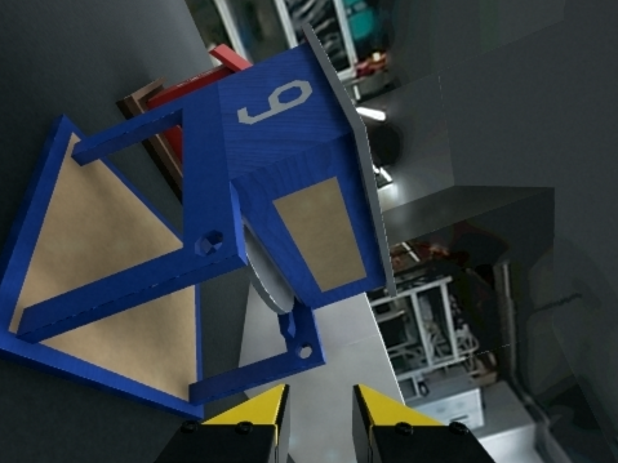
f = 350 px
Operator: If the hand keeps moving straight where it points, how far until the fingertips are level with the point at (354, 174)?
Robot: 55 millimeters
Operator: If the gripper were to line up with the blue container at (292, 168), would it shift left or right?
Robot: left
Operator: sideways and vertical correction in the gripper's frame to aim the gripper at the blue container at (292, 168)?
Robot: 11 millimeters to the left and 88 millimeters up
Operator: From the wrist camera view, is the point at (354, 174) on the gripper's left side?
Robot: no
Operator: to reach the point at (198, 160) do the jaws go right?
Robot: no
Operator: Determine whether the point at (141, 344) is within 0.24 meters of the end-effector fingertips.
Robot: yes
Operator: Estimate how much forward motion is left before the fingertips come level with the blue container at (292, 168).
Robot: 45 millimeters
